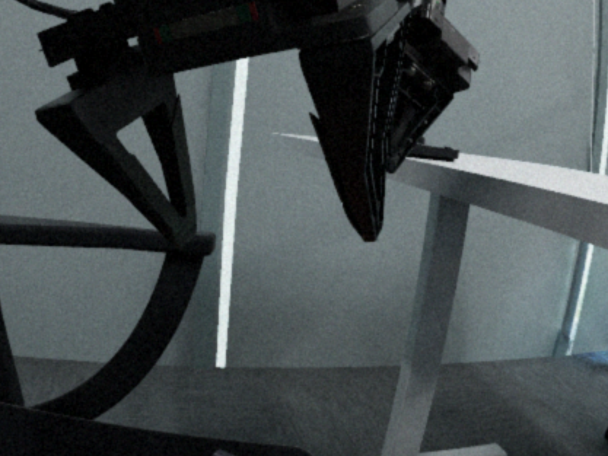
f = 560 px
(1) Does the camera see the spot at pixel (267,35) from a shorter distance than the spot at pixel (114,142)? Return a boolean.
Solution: True
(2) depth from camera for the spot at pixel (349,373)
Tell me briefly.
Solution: 187.9 cm from the camera.
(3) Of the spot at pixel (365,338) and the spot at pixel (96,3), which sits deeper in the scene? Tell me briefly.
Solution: Looks like the spot at pixel (365,338).
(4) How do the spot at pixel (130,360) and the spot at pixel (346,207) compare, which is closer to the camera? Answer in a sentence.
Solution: The closer one is the spot at pixel (346,207).
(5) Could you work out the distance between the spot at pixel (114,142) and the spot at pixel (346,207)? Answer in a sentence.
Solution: The distance is about 8.8 cm.
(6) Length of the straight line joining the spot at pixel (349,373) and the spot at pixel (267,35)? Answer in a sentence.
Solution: I'd say 183.1 cm.
